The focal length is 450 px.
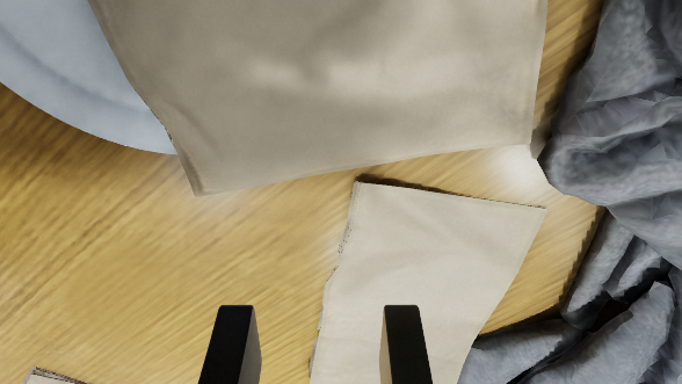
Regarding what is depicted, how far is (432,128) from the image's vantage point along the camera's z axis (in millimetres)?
201

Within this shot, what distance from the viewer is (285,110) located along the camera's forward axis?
7.35 inches

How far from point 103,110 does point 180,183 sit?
48mm

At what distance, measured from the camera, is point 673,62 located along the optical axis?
0.542 feet

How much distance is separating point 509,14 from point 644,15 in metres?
0.048

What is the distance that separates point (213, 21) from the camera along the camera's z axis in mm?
156

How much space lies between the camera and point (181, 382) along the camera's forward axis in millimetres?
318

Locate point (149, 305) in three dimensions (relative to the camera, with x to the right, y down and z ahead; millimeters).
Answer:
(-113, 66, 269)

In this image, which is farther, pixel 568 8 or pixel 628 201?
pixel 628 201

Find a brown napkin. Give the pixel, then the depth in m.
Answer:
(354,45), 0.169 m

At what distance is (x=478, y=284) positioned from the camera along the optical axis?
0.866ft

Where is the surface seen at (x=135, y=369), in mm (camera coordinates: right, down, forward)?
(-137, 117, 307)

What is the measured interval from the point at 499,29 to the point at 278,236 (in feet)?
0.476

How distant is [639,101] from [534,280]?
12.8 cm

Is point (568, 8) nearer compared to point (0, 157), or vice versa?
point (568, 8)

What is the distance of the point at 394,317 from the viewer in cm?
9.3

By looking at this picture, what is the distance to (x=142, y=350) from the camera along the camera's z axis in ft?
0.969
